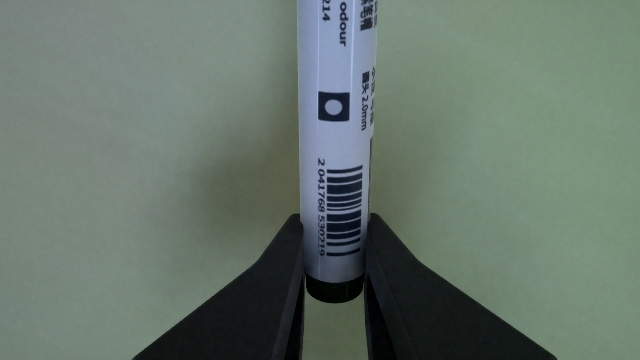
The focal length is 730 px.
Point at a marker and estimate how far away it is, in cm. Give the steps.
Location: (348, 77)
Edges: (299, 152), (373, 152)
Size in the image = 373 - 299 = 74 px
Physical size ≈ 1.5 cm
Distance from the camera = focal length * physical size / size in the image = 730 * 1.5 / 74 = 14.8 cm
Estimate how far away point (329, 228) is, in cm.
15.5
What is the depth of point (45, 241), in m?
0.333
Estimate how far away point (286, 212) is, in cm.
33.3
